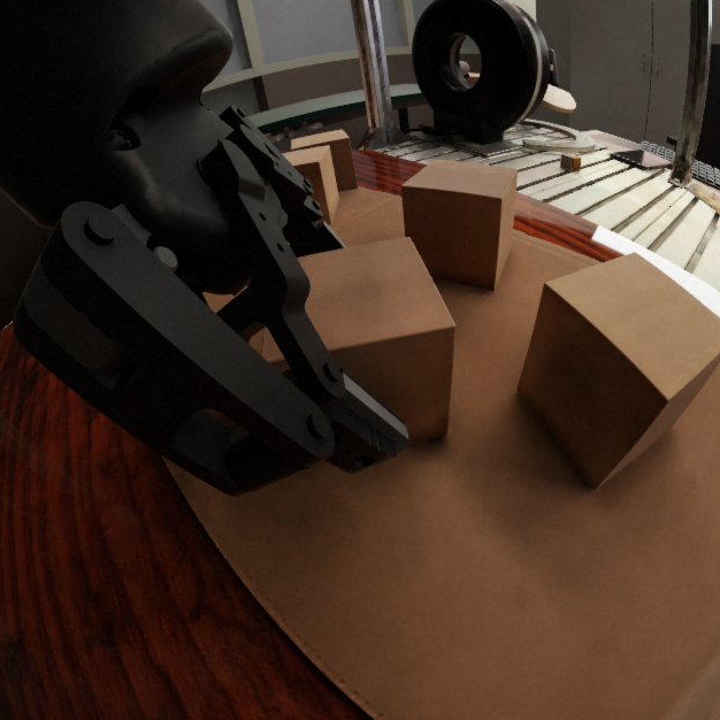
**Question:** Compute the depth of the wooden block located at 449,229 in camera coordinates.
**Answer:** 192 mm

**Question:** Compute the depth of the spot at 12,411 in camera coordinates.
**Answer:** 212 mm

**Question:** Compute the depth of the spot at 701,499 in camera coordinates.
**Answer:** 98 mm

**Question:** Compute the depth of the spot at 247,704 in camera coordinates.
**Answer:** 84 mm

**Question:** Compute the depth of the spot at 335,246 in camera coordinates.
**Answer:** 158 mm

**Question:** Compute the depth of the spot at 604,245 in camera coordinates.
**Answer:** 245 mm

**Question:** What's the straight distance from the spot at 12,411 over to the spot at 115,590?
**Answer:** 224 mm

